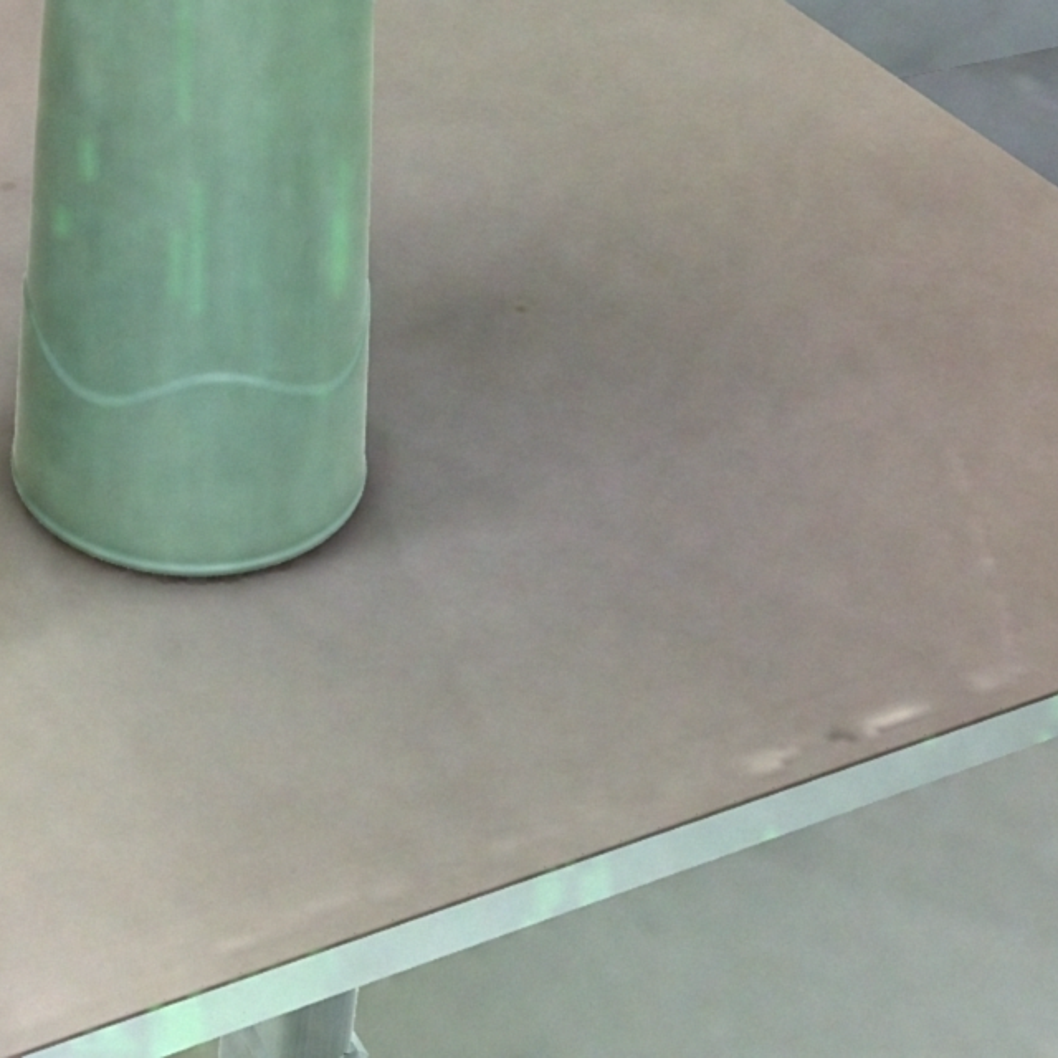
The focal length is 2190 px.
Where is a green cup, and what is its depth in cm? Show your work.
Position in the image: (126, 288)
Opposite edges: (23, 282), (370, 290)
Size in the image = √((370 − 23)² + (290 − 282)²) = 347 px
Real size ≈ 8.0 cm
Depth = focal length × real size / size in the image = 2190 × 8.0 / 347 = 50.5 cm
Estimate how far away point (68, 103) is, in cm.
46.3
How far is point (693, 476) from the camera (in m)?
0.561
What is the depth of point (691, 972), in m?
1.581
